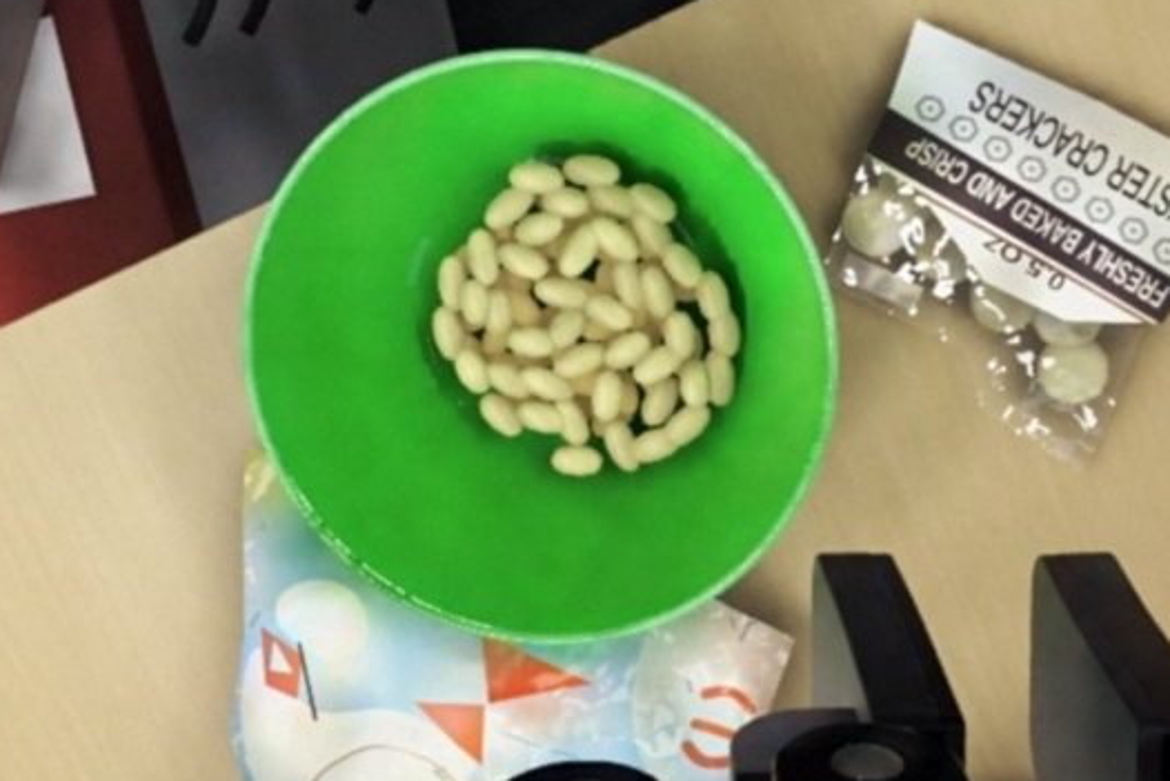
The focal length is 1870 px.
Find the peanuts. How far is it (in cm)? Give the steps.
Pixel: (532, 337)
Endpoints: (501, 193), (673, 451)
Size in pixels = √((673 − 501)² + (451 − 193)²) = 310 px
Real size ≈ 8.8 cm
Distance = focal length × real size ÷ size in pixels = 1870 × 8.8 ÷ 310 = 53.1 cm
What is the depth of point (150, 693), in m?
0.61
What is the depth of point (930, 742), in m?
0.12
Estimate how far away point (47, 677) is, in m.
0.61
